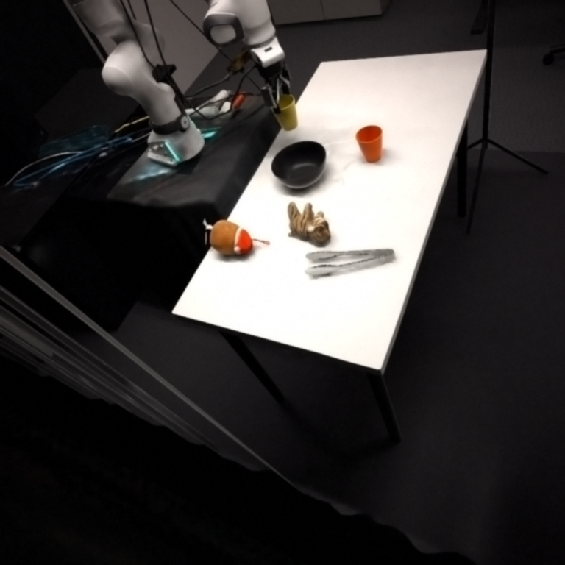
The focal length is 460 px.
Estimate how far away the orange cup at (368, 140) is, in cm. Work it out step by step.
Actual size: about 10.4 cm
Edges: (368, 125), (368, 162)
Apparent size = 162 - 125 = 37 px
Depth = focal length * actual size / apparent size = 460 * 10.4 / 37 = 129.3 cm
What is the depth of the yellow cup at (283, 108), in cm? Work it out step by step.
Actual size: about 10.7 cm
Edges: (281, 95), (287, 130)
Apparent size = sqrt((287 - 281)^2 + (130 - 95)^2) = 36 px
Depth = focal length * actual size / apparent size = 460 * 10.7 / 36 = 136.7 cm
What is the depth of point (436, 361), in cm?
172.8
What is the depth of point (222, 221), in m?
1.286
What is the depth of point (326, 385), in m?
1.808
